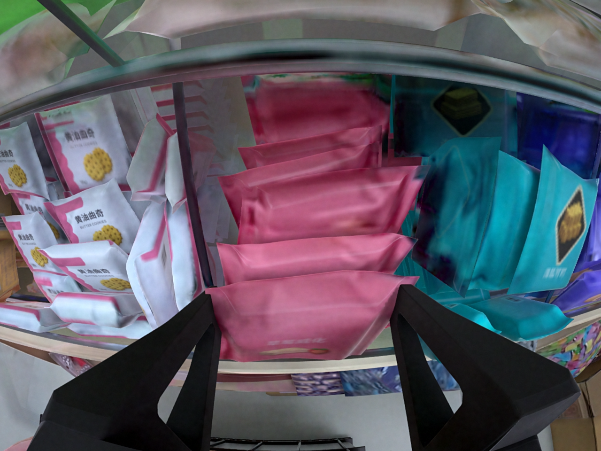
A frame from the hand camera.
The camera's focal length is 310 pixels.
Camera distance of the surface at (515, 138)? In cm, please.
Close to 16.4cm.
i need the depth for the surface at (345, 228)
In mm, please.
About 137mm.
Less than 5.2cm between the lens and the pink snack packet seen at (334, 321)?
no
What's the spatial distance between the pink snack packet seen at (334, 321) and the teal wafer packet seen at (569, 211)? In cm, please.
Approximately 11.8cm.
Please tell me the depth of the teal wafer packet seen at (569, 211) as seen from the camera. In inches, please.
Maybe 4.1in.
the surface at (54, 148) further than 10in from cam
no
